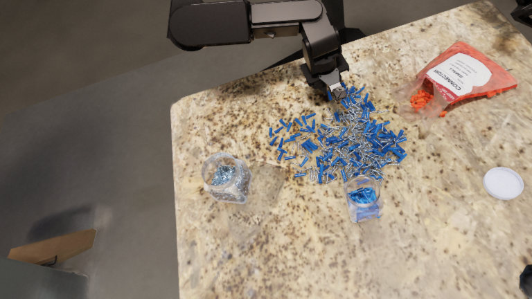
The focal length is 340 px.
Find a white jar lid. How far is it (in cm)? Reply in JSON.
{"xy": [503, 188], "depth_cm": 70.8}
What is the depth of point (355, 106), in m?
0.876
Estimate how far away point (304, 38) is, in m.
0.735
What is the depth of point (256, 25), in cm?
72.4
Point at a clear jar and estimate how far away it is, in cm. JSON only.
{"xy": [239, 183], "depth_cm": 77.8}
